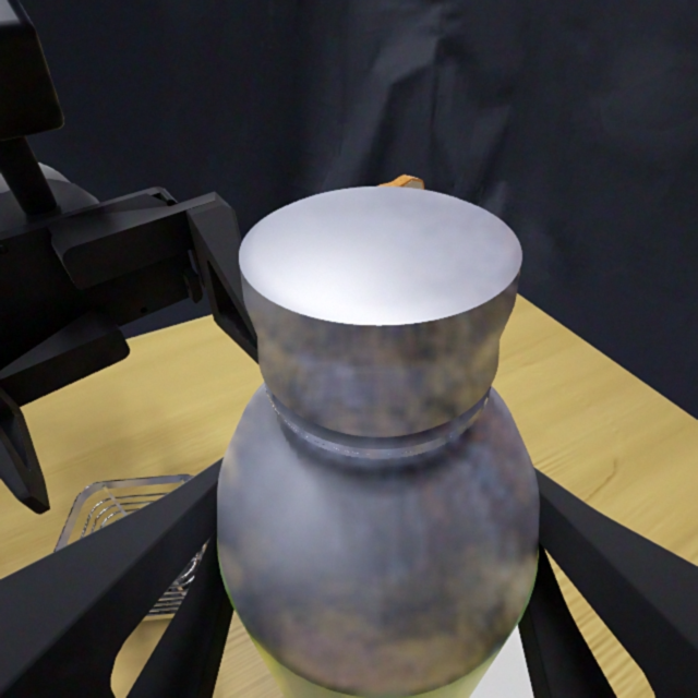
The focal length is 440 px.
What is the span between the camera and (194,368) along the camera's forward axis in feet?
1.894

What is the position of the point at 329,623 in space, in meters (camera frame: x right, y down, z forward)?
(-0.003, 0.036, 0.057)

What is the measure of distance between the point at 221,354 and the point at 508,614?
566mm

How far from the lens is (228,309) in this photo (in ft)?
0.727

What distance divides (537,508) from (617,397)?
53.6 cm

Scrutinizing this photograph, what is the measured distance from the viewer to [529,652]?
8.7cm

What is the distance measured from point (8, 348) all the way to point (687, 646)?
0.814ft

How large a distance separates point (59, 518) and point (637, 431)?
0.609 metres

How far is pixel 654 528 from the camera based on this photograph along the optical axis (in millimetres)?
401

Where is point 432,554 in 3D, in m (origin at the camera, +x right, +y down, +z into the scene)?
(0.010, 0.026, 0.055)

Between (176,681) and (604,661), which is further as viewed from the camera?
(604,661)

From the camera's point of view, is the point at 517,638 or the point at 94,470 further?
the point at 94,470

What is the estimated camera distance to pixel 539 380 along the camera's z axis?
0.544 m

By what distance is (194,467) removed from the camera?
18.25 inches

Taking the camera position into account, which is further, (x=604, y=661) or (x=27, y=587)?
(x=604, y=661)

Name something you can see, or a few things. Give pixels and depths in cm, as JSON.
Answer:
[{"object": "wire cutlery holder", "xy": [135, 481], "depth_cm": 34.5}]

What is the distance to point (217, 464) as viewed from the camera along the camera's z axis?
9.5 centimetres

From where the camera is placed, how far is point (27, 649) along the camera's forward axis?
0.143 ft
